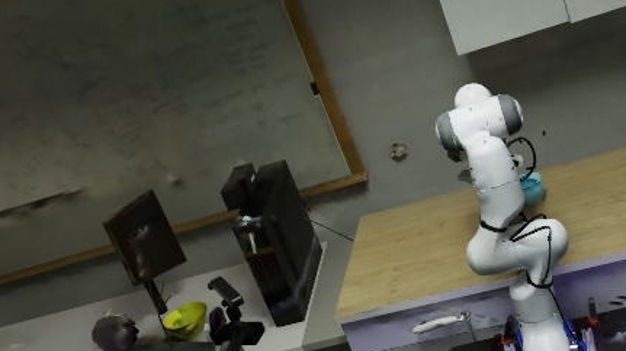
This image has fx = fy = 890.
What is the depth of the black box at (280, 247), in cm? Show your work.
Actual size ≈ 47.0 cm
Edge pixels: (255, 186), (306, 310)
Apparent size = √((306 − 255)² + (310 − 186)²) = 134 px
Depth = focal length × actual size ÷ apparent size = 890 × 47.0 ÷ 134 = 312.2 cm
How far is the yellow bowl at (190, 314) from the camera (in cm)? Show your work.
Actual size ≈ 14.3 cm
Edge pixels: (169, 330), (206, 312)
Apparent size = √((206 − 169)² + (330 − 312)²) = 41 px
Depth = focal length × actual size ÷ apparent size = 890 × 14.3 ÷ 41 = 310.4 cm
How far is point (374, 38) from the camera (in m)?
3.32
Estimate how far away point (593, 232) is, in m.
2.58
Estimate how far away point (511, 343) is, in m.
2.50
